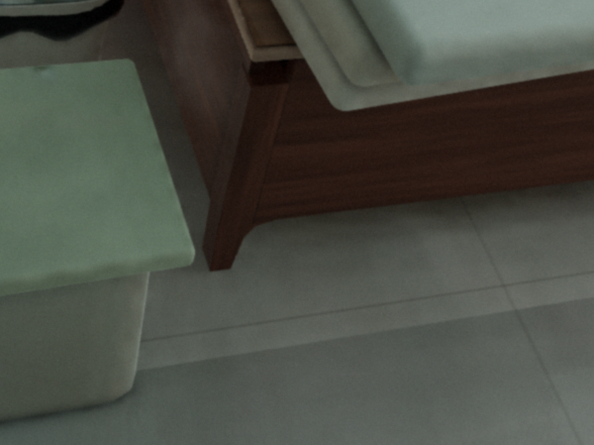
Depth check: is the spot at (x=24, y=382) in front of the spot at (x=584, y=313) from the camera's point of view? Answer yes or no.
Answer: Yes
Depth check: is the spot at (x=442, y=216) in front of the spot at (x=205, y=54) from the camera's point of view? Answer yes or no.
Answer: No
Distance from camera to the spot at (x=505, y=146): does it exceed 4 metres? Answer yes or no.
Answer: No
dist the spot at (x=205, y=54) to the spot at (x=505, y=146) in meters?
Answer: 0.45
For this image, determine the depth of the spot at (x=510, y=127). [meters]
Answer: 1.84
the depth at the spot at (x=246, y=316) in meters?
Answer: 1.86
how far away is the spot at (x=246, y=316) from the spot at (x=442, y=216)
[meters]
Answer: 0.38
